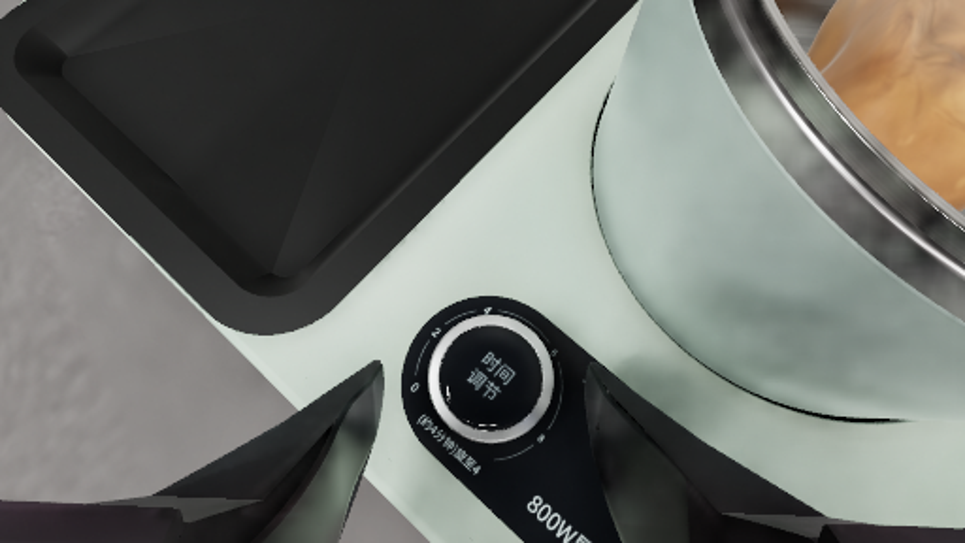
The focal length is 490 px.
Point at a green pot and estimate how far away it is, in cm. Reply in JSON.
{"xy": [869, 295], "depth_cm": 7.7}
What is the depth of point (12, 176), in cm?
22.1
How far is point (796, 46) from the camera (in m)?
0.068
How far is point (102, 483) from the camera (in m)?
0.185
